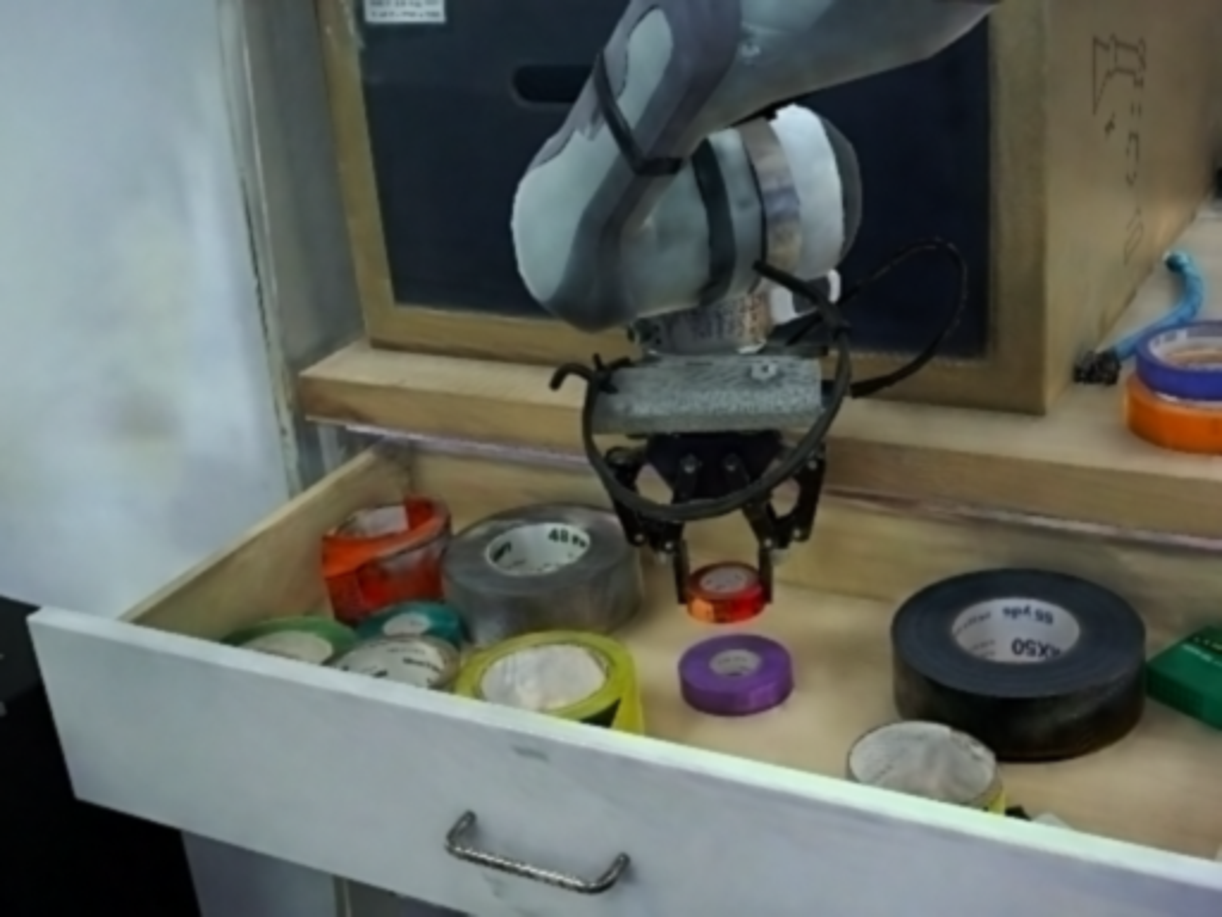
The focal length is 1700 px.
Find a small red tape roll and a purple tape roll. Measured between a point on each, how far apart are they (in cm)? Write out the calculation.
Small red tape roll: pixel (726, 579), depth ≈ 108.9 cm
Purple tape roll: pixel (772, 665), depth ≈ 109.2 cm
Offset across the image ≈ 6.3 cm
Depth offset = 109.2 − 108.9 = 0.3 cm
Total distance = √(offset across the image² + depth offset²) = √(6.3² + 0.3²) = 6.3 cm
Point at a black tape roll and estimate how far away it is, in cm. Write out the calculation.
Location: (1087, 653)
Opposite edges: (892, 666), (1145, 666)
Span in the image = 1145 − 892 = 253 px
Physical span ≈ 14.8 cm
Distance = focal length × physical span / span in the image = 1700 × 14.8 / 253 = 99.4 cm
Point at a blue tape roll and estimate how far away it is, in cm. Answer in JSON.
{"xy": [1158, 340], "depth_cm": 107.5}
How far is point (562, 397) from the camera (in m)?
1.194
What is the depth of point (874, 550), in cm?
117.6
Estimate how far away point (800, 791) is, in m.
0.823
